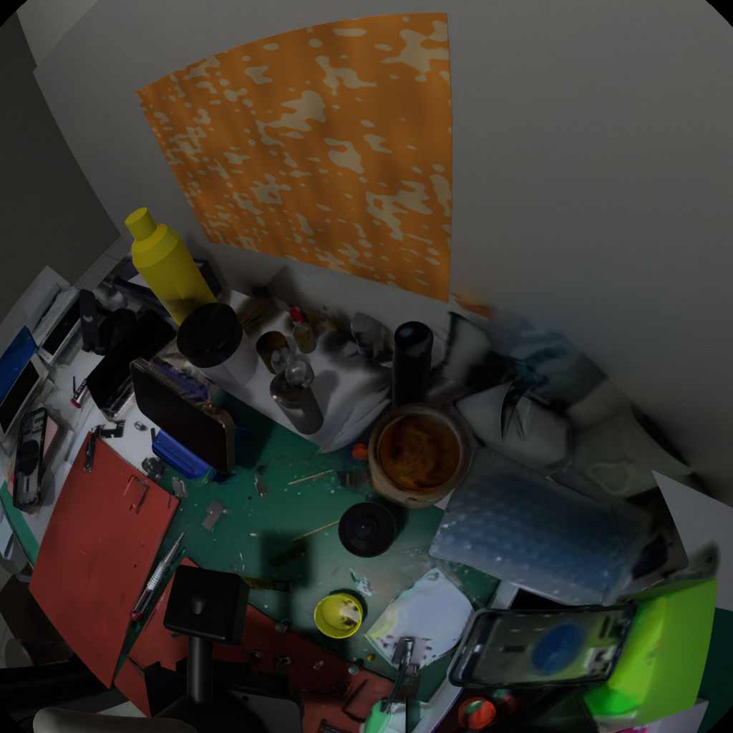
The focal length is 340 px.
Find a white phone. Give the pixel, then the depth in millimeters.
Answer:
(28,378), 374 millimeters

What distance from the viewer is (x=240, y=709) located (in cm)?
11.3

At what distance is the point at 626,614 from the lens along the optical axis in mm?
186

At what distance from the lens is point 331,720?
19.4cm

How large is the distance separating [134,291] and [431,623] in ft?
1.807

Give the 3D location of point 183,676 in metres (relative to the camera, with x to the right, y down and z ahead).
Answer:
(-0.109, 0.185, 0.125)

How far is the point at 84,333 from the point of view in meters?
0.402

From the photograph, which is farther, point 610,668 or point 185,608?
point 610,668

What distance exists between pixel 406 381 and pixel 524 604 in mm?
239

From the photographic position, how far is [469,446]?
0.900ft

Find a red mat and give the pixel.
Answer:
(71, 574)

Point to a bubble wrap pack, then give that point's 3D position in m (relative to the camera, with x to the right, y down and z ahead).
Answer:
(499, 521), at (0.107, 0.125, 0.244)

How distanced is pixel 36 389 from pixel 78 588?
31.4 cm

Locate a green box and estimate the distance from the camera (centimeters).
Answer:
(671,606), 16.8 centimeters

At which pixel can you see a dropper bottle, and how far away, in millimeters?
[306,347], 386 millimeters

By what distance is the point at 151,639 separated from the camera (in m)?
0.230

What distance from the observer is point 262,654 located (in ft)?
0.758

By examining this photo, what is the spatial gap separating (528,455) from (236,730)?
29.0 centimetres

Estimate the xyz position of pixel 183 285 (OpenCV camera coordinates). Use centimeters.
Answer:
(-19.5, -8.6, 32.4)

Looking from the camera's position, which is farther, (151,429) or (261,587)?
(151,429)

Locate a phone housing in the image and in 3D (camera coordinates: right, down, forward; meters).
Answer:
(489,653), at (0.097, 0.227, 0.192)

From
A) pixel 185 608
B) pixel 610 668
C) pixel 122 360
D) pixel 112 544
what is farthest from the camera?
pixel 122 360

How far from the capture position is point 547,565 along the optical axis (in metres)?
0.222
